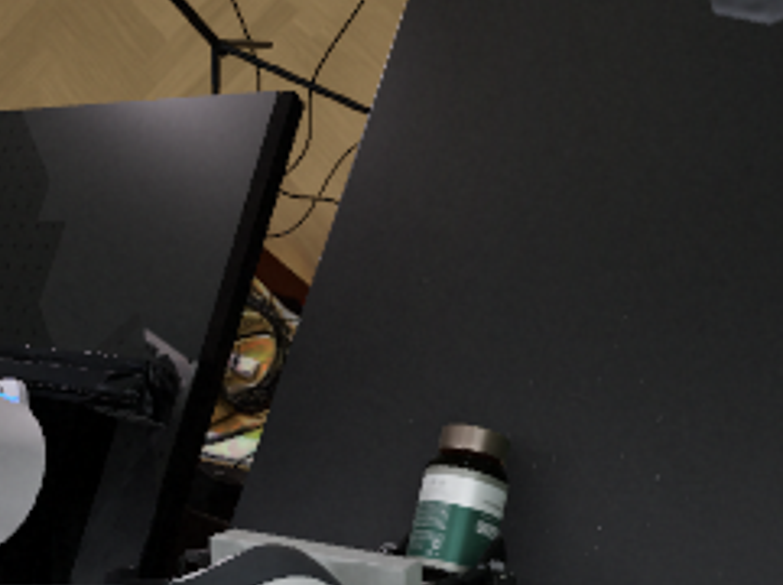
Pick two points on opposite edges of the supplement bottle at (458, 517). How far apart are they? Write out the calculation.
Real span ~ 6.2 cm
Opposite edges: (416, 508), (500, 527)
Span in the image = sqrt((500 - 416)**2 + (527 - 508)**2) = 86 px
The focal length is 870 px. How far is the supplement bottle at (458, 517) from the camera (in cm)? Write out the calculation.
Distance from the camera = focal length * real span / span in the image = 870 * 6.2 / 86 = 62.7 cm
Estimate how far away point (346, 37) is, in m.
1.95
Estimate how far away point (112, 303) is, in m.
0.91
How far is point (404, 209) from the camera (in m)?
0.81
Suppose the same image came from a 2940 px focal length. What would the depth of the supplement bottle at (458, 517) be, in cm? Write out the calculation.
Distance from the camera = focal length * real span / span in the image = 2940 * 6.2 / 86 = 212.0 cm
